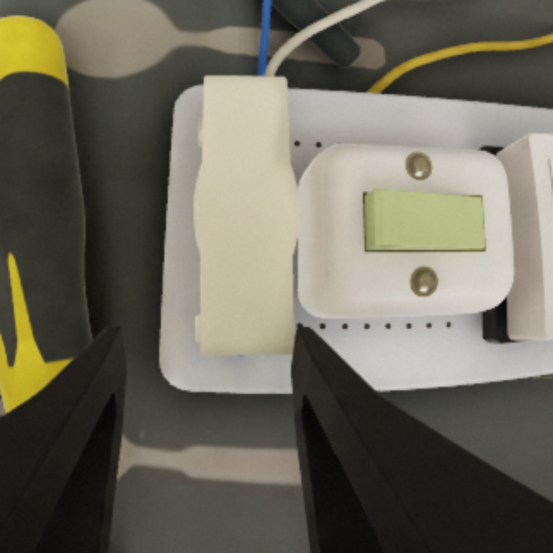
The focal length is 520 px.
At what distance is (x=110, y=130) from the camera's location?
164 mm

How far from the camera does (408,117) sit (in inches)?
6.29

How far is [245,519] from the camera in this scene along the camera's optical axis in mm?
161

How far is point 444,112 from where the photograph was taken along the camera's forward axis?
0.529ft

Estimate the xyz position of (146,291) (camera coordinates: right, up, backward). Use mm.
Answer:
(-41, -6, -162)

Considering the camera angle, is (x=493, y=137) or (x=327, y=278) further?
(x=493, y=137)

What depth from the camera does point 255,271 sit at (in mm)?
114

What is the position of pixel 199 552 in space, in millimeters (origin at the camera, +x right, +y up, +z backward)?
(-23, -95, -158)

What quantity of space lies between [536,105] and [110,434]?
0.191 meters

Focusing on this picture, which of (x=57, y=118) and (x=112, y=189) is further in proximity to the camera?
(x=112, y=189)

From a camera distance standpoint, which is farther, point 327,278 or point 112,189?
point 112,189

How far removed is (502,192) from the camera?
12.9 centimetres

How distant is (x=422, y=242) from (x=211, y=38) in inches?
4.31

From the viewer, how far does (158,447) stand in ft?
0.523

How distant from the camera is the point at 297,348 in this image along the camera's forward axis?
111mm

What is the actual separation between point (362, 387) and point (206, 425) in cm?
9.1

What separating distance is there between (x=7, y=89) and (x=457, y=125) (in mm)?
144
